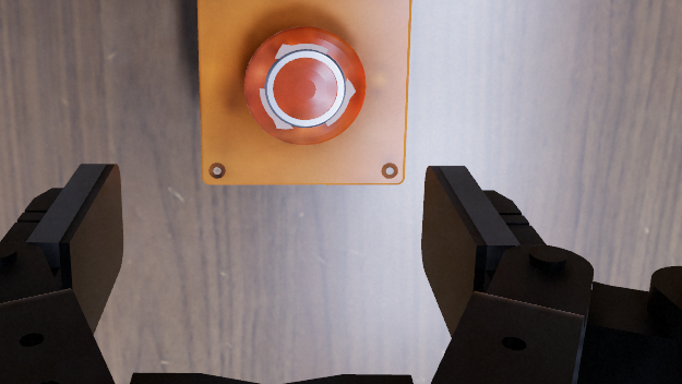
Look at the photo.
pixel (282, 339) vertical offset from gripper line, tool frame: down: 14.0 cm
jaw tip to the orange box at (274, 16) distance: 11.5 cm
pixel (282, 339) offset from gripper (L/R): right: 0.5 cm
measured depth of pixel (282, 339): 35.7 cm
